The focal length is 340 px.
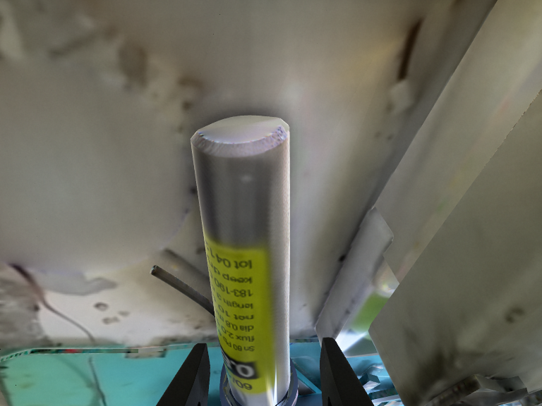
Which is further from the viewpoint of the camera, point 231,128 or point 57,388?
point 57,388

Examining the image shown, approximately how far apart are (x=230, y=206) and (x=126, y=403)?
11.7cm

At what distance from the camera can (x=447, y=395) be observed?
68mm

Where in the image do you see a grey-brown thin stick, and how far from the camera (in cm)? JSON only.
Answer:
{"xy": [195, 295], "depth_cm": 9.4}

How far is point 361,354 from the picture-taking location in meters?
0.128

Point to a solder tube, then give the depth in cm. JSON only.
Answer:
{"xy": [241, 296], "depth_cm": 7.4}

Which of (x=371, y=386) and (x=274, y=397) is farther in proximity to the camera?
(x=371, y=386)

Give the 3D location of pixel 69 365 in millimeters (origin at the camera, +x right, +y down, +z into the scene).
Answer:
(-65, 52, 111)

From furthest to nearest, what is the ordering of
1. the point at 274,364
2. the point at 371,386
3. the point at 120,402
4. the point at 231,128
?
the point at 371,386, the point at 120,402, the point at 274,364, the point at 231,128

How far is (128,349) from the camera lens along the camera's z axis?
114mm

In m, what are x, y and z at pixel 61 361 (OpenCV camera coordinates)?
(-0.066, 0.050, 0.108)

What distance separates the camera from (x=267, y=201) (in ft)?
0.208

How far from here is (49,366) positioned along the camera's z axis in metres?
0.109

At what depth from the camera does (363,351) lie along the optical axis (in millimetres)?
127

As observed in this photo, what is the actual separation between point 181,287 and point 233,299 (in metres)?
0.021

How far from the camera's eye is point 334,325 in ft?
0.370

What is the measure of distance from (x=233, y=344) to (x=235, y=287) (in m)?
0.020

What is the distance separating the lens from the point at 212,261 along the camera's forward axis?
0.074 m
